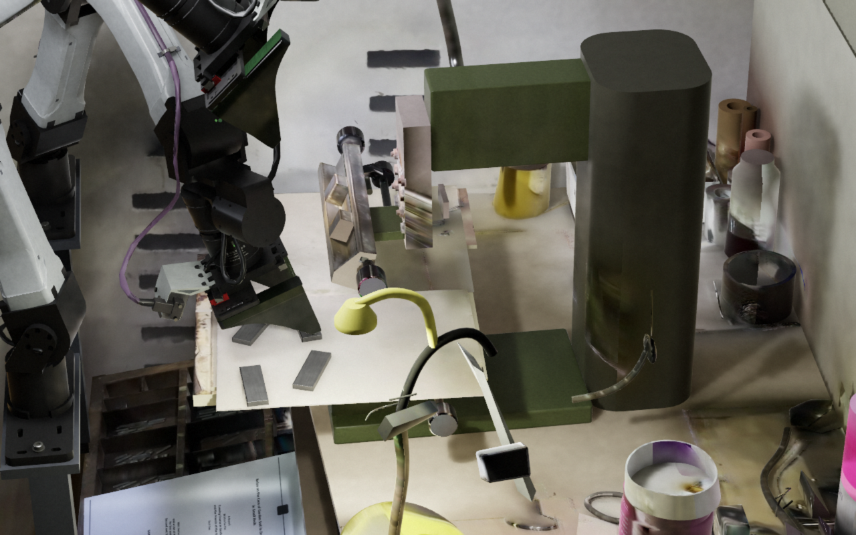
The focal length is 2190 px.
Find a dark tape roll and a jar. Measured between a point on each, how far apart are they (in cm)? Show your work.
Dark tape roll: pixel (760, 277), depth ≈ 277.0 cm
Jar: pixel (755, 177), depth ≈ 276.2 cm
Gap in the image plane ≈ 12.7 cm
Depth gap = 277.0 − 276.2 = 0.8 cm
Straight-line distance = √(gap in the image plane² + depth gap²) = √(12.7² + 0.8²) = 12.7 cm
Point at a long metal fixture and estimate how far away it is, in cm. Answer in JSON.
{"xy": [344, 239], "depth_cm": 242.0}
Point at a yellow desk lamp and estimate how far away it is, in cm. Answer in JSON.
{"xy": [399, 511], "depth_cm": 216.9}
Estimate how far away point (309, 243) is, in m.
2.660
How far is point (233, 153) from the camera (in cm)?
238.9
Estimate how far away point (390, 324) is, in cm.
250.1
